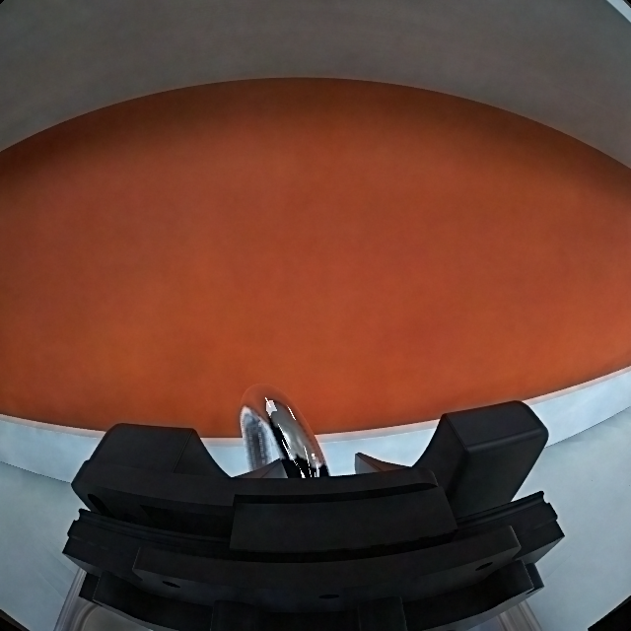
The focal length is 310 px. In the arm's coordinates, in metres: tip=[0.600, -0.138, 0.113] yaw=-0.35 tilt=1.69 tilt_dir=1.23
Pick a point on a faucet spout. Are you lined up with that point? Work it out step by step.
Faucet spout: pixel (257, 409)
Where the gripper would land, going straight down: (323, 597)
Gap right in the picture: about -0.032 m
Gap up in the picture: about 0.008 m
Picture right, in the arm's axes = (cos(yaw), sin(yaw)) = (cos(-0.35), sin(-0.35)) = (0.939, -0.343)
Picture up, in the arm's axes = (-sin(yaw), cos(yaw)) = (0.343, 0.939)
Move = gap right * picture right + gap up * picture up = -0.032 * (0.939, -0.343) + 0.008 * (0.343, 0.939) = (-0.027, 0.018) m
New position = tip + move = (0.600, -0.138) + (-0.027, 0.018) = (0.573, -0.120) m
Length of the move = sqrt((-0.027)^2 + 0.018^2) = 0.032 m
Lined up (within 0.02 m)? 0.032 >= 0.02, so no
